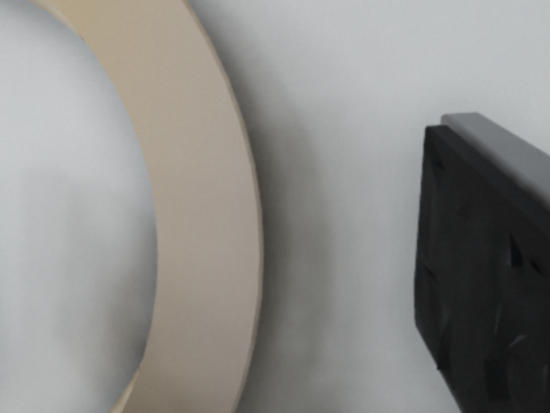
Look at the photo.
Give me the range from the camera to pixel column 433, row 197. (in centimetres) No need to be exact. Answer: Depth: 7 cm.
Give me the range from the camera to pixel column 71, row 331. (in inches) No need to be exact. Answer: 4 in from the camera.
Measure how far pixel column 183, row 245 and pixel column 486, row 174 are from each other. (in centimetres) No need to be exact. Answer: Straight line: 3 cm.
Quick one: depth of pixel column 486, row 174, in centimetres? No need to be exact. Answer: I'd say 6 cm.
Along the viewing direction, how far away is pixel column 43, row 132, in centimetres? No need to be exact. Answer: Pixel column 43, row 132 sits about 10 cm away.
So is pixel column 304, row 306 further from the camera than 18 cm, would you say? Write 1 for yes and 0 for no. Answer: 0
